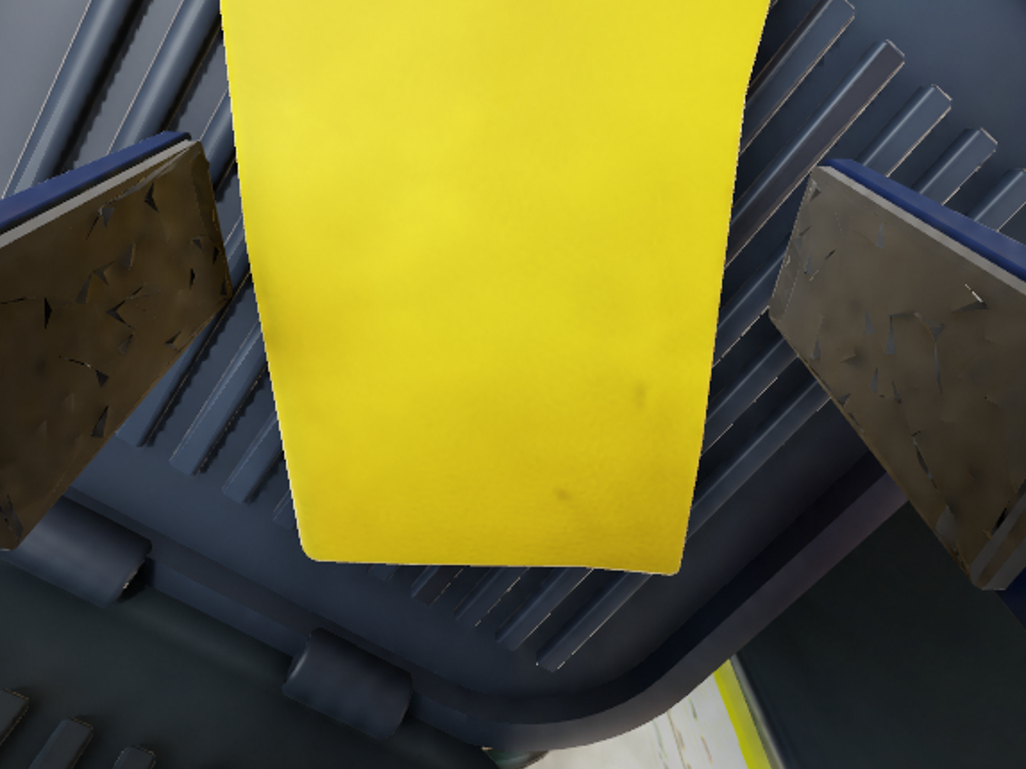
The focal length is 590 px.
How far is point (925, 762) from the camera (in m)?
0.476
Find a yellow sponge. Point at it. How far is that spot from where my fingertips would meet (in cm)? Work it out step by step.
Where the fingertips would meet: pixel (504, 232), depth ≈ 9.1 cm
Yellow sponge: pixel (474, 197), depth ≈ 8.1 cm
Ahead = object depth − fingertip depth = 8.1 − 9.1 = -1.0 cm
Right of the fingertips ≈ -0.4 cm
Down from the fingertips ≈ -0.4 cm
Distance = √(ahead² + right² + down²) = √((-1.0)² + (-0.4)² + (-0.4)²) = 1.1 cm
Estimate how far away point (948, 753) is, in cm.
46.3
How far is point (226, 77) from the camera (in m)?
0.100
